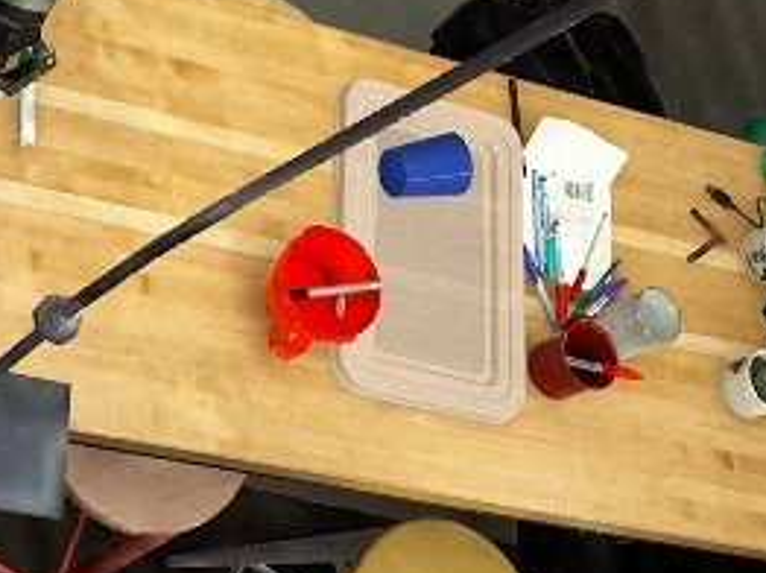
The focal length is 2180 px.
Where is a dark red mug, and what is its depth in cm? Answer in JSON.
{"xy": [574, 337], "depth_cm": 277.7}
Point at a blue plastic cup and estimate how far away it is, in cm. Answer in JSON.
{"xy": [419, 162], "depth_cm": 269.8}
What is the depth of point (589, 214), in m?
2.904
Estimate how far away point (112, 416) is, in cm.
246.8
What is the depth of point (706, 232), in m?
2.999
